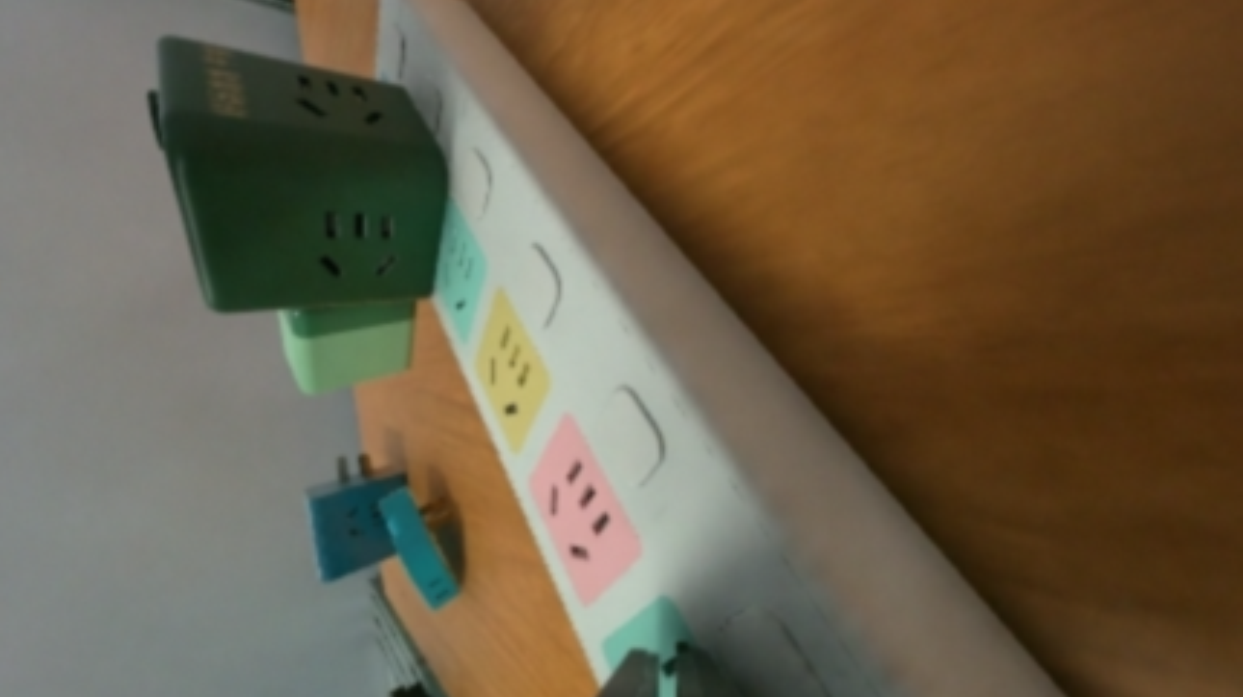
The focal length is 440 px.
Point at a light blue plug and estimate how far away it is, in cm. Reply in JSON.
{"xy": [406, 530], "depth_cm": 24.8}
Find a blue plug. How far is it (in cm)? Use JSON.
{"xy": [359, 524], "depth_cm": 31.5}
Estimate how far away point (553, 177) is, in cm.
10.2
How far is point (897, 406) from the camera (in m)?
0.075
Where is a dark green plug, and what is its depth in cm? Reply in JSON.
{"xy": [351, 209], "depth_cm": 11.8}
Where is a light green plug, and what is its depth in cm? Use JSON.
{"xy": [371, 345], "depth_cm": 16.5}
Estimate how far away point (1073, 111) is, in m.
0.056
